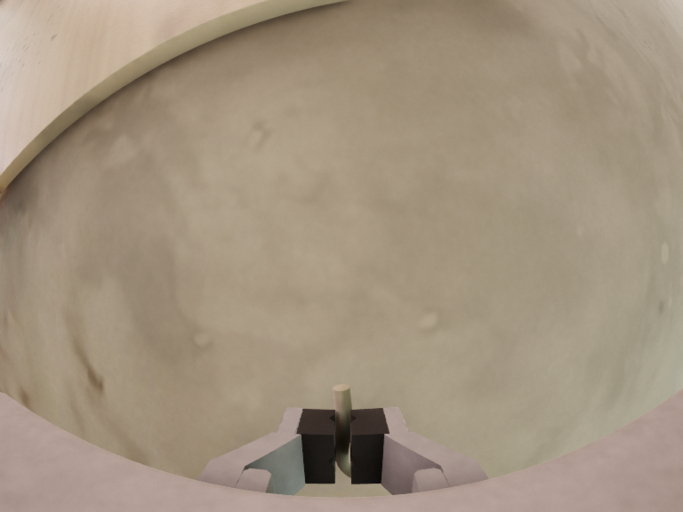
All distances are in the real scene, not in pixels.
Q1. Now find how far the spot at pixel column 149, row 362 is from the spot at pixel column 299, row 301. Round it.
A1. About 10 centimeters

Q2. Now find how far the spot at pixel column 407, row 138 is from the spot at pixel column 404, row 207. Round it.
A2. About 4 centimeters

Q3. Now find how far the spot at pixel column 530, row 329 is from the spot at pixel column 393, row 276. Round it.
A3. About 9 centimeters

Q4. So how far away from us is the spot at pixel column 404, row 207 in this picture? Round it.
A4. About 14 centimeters

Q5. Tell me how far into the scene the spot at pixel column 407, row 138 sits, measured from the camera. Round it.
A5. About 14 centimeters

